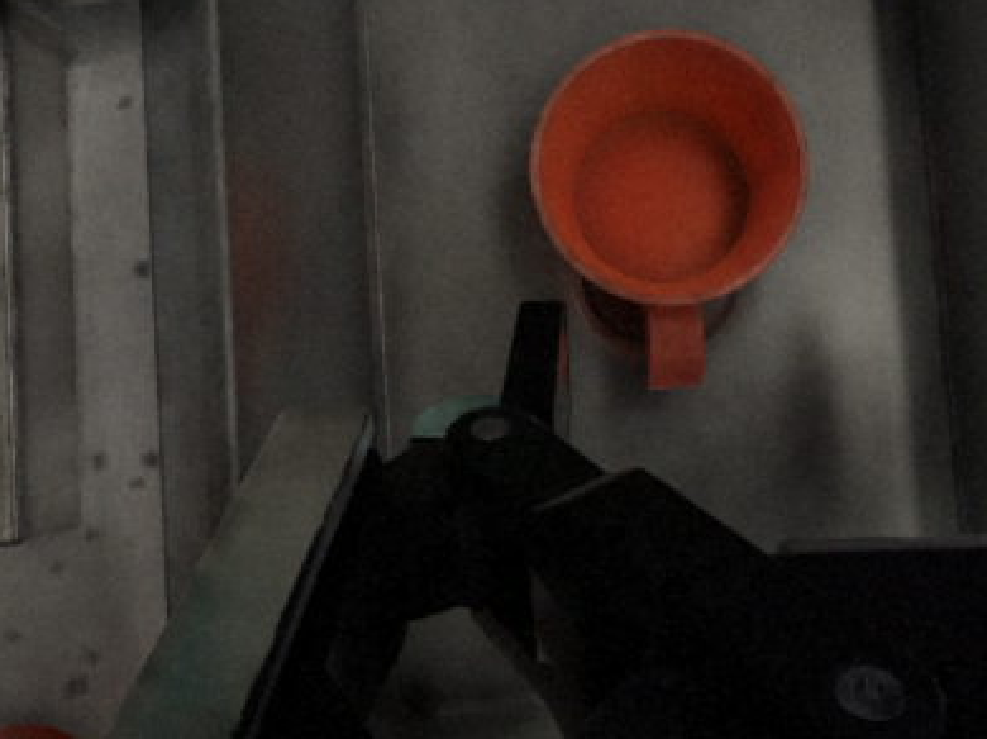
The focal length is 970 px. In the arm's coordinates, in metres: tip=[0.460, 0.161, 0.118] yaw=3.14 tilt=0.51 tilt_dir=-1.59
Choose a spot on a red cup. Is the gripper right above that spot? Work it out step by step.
Red cup: pixel (656, 122)
Spot straight below the gripper: (742, 324)
Offset right in the picture ≈ -0.020 m
Offset up in the picture ≈ 0.050 m
Picture right, in the arm's axes = (cos(yaw), sin(yaw)) = (cos(3.14), sin(3.14)) = (-1.000, 0.002)
Picture up, in the arm's axes = (-sin(yaw), cos(yaw)) = (-0.002, -1.000)
Move = offset right · picture right + offset up · picture up = -0.020 · (-1.000, 0.002) + 0.050 · (-0.002, -1.000) = (0.020, -0.050) m
Goal = tip + move = (0.460, 0.161) + (0.020, -0.050) = (0.480, 0.111) m
Distance to move = √(0.020² + (-0.050)²) = 0.054 m
Lined up (within 0.02 m)? 0.054 ≥ 0.02, so no
